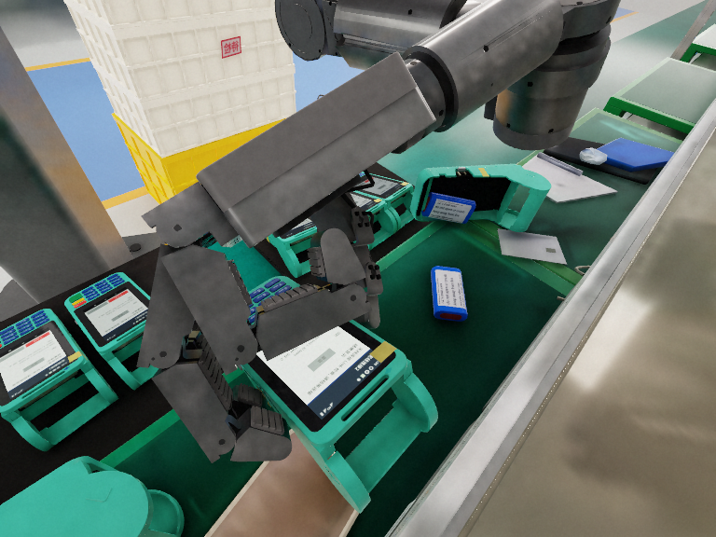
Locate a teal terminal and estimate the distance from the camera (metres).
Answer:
(293, 383), 0.211 metres

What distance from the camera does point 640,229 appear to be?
1.265ft

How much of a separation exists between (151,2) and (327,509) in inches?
52.85

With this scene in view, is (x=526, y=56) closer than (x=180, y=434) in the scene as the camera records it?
Yes

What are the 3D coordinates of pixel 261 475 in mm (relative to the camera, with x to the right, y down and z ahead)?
(-72, 156, 261)

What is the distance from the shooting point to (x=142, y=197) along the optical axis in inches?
67.24

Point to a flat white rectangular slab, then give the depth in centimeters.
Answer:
[570, 185], 58.5 centimeters

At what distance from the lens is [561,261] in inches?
18.14

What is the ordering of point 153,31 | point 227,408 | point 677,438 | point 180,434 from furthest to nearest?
1. point 153,31
2. point 180,434
3. point 677,438
4. point 227,408

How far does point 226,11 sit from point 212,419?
1407 mm

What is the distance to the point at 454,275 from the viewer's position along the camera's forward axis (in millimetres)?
406

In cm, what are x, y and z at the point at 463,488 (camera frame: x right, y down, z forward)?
(6.2, 12.8, 20.2)

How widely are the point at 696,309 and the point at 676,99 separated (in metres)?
0.964

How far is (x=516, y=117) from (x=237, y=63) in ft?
4.315

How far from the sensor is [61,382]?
35.9 centimetres

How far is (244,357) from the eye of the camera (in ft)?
0.466

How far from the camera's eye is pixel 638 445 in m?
0.225

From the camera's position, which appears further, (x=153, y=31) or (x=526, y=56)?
(x=153, y=31)

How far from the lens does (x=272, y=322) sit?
145mm
